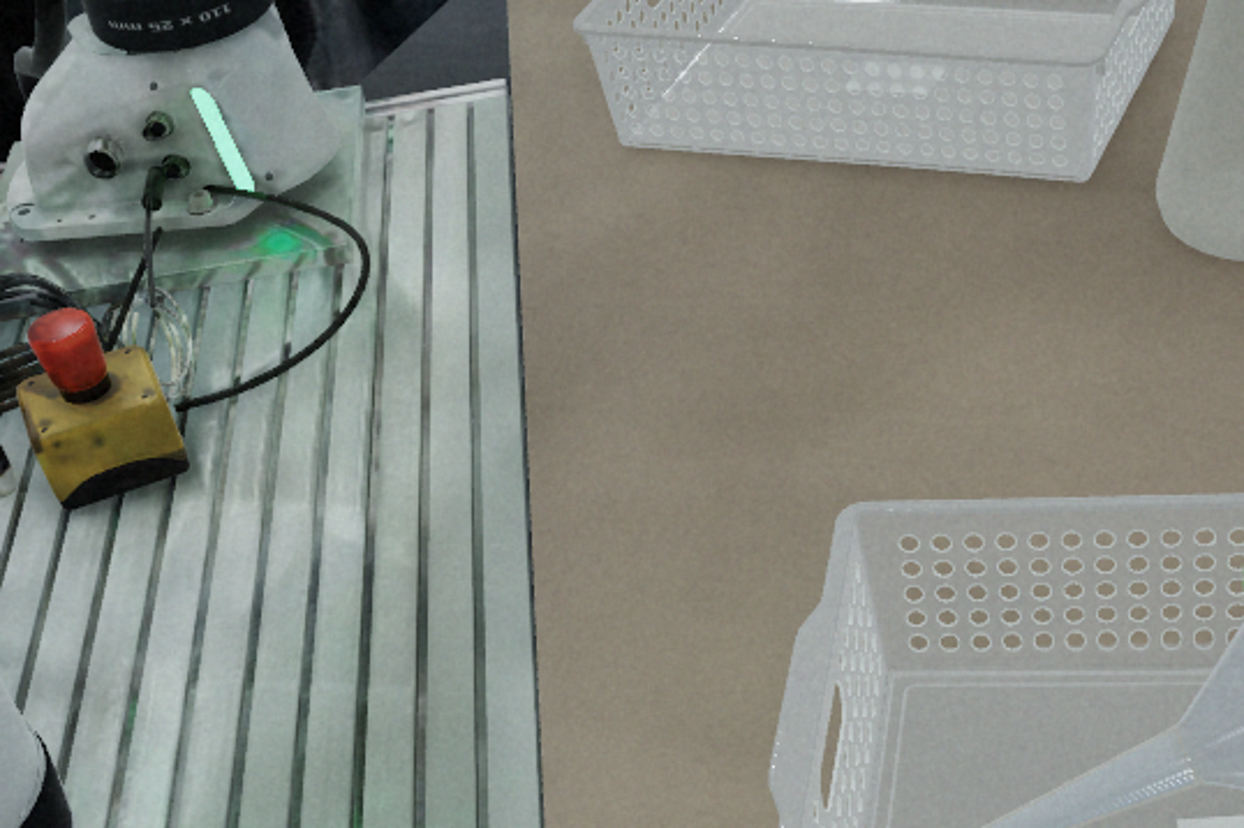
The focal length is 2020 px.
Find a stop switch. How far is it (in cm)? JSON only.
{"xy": [89, 412], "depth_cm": 113.4}
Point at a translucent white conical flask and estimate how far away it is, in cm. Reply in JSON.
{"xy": [1240, 144], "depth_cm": 92.4}
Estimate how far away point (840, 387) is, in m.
0.919
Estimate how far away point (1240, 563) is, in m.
0.797
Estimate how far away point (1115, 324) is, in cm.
93.1
